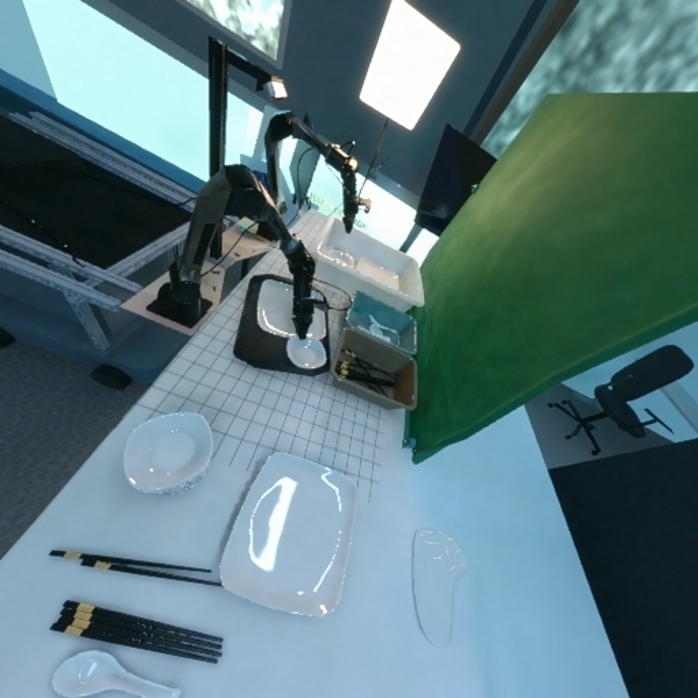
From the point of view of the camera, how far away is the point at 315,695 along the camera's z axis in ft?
1.330

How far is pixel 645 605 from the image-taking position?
66.1 cm

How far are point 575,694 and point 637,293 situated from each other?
0.927m

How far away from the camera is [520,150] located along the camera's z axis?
91.0 cm

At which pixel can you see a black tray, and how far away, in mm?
[269, 345], 763 mm

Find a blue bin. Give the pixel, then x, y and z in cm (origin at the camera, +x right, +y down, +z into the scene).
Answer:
(356,315), at (3.2, -14.4, 103.3)

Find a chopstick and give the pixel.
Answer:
(108,638)

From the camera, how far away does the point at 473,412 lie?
59.0 cm

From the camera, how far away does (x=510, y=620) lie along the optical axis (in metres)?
0.598

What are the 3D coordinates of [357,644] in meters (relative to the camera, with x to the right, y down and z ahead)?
(0.017, 0.571, 0.462)

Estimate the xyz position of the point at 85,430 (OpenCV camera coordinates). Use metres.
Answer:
(-1.132, 0.348, 1.026)

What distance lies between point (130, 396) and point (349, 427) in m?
1.153

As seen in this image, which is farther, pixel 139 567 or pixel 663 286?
pixel 139 567

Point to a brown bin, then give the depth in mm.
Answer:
(379, 356), 890 mm

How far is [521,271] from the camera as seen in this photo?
639mm

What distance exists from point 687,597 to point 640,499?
21.9cm

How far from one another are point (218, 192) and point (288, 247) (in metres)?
0.195

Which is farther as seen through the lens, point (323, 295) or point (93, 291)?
point (323, 295)

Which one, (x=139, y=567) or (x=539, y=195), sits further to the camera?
(x=539, y=195)

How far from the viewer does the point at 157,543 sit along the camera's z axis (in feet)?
1.410

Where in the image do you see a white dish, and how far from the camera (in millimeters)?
[308, 353], 805 millimeters

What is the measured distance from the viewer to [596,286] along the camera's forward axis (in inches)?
17.56

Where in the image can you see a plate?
(310, 525)
